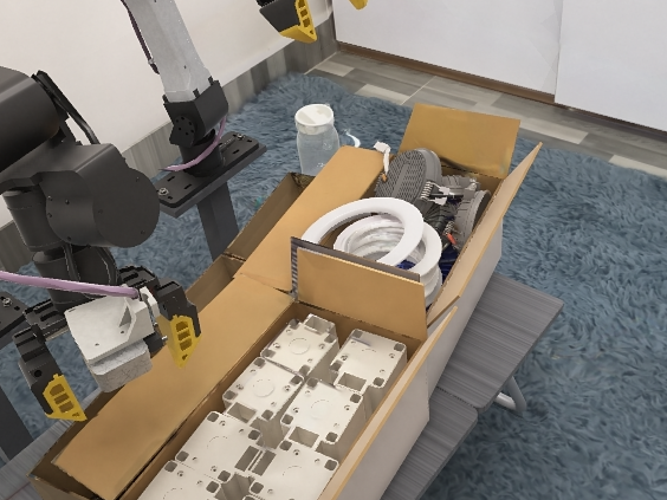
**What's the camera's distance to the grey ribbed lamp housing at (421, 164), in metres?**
Roughly 0.899 m

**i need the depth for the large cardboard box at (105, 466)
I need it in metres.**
Roughly 0.681 m

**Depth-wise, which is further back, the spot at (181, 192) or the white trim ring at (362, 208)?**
The spot at (181, 192)

